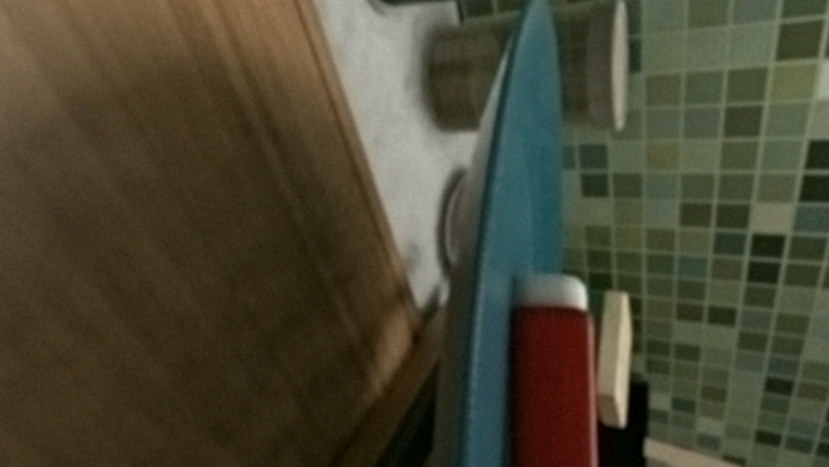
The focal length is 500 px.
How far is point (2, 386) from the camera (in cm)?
14.8
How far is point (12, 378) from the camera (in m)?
0.150
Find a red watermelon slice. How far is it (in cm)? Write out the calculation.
Pixel: (555, 343)
Opposite edges: (508, 464), (595, 464)
Apparent size = 595 − 508 = 87 px
Real size ≈ 3.1 cm
Distance from the camera = focal length × real size / apparent size = 500 × 3.1 / 87 = 17.8 cm
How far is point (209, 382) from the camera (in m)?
0.215
